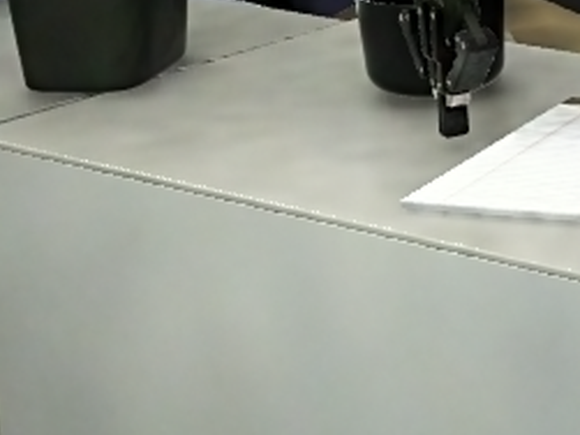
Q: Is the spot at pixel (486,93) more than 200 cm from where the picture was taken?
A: Yes
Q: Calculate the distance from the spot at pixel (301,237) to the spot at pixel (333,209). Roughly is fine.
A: 3 cm
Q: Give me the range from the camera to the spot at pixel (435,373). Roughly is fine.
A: 232 cm
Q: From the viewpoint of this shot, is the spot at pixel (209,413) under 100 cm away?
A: No
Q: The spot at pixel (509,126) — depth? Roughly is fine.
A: 257 cm
